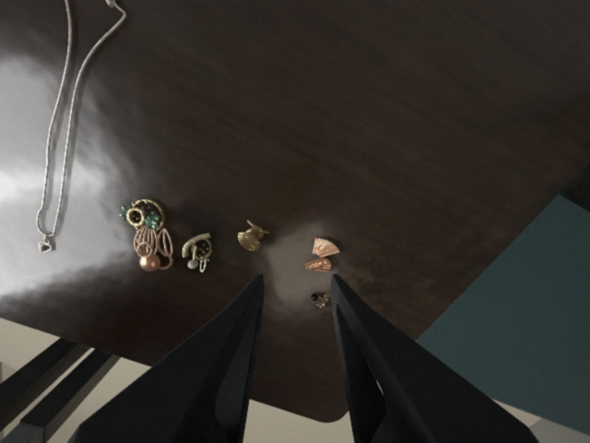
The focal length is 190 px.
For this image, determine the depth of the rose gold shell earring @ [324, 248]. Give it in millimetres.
Around 157 millimetres.
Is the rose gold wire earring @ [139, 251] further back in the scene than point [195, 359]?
Yep.
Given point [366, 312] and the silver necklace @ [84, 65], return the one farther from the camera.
The silver necklace @ [84, 65], I'd say.
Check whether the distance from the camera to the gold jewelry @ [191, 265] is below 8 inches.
Yep.
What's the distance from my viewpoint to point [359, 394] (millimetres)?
It's roughly 75 millimetres from the lens.
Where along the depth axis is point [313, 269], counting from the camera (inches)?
Close to 6.4 inches.
